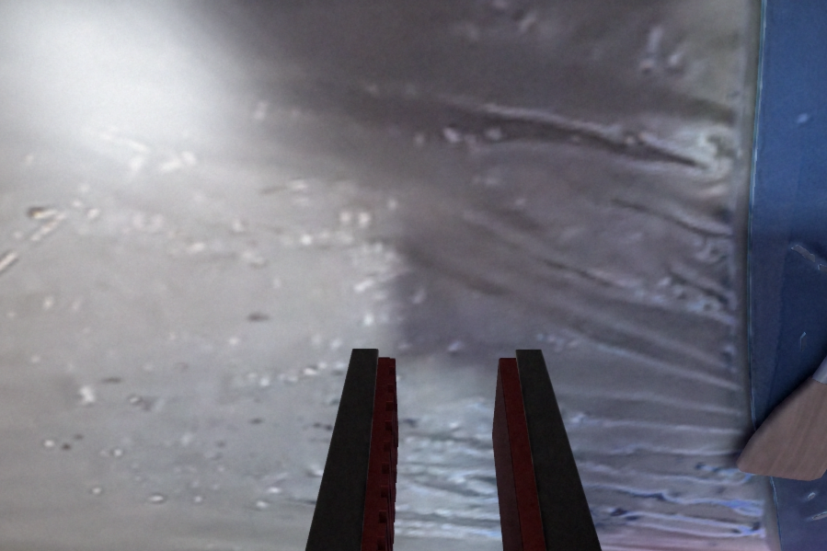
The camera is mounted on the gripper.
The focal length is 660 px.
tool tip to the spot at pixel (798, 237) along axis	48 millimetres
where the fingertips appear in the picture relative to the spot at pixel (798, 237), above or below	below
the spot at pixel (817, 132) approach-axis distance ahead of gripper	52 millimetres
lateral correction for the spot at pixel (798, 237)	right
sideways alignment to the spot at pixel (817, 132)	right 81 millimetres
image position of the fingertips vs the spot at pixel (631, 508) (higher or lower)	higher
